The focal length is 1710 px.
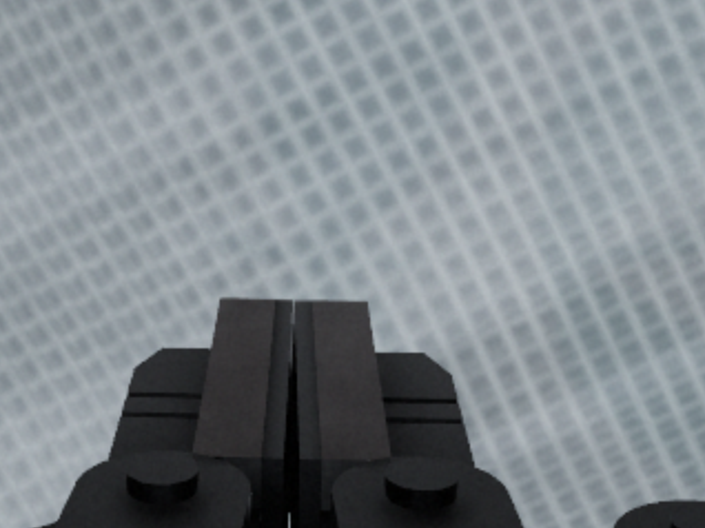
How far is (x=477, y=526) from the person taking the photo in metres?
0.112

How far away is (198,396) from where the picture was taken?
14.4 centimetres

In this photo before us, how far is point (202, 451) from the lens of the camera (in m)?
0.124

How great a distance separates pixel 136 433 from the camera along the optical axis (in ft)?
0.446

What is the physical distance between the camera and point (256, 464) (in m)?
0.123

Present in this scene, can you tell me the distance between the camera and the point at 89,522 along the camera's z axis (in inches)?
4.36

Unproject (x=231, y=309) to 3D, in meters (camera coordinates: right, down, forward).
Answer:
(-0.011, 0.004, 0.152)

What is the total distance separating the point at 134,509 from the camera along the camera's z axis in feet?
0.370

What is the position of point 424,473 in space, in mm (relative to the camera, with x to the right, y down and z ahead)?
(5, 14, 116)

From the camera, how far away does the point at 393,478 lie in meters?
0.115

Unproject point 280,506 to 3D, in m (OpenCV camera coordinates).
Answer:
(-0.005, 0.018, 0.124)

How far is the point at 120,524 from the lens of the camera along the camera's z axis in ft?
0.363
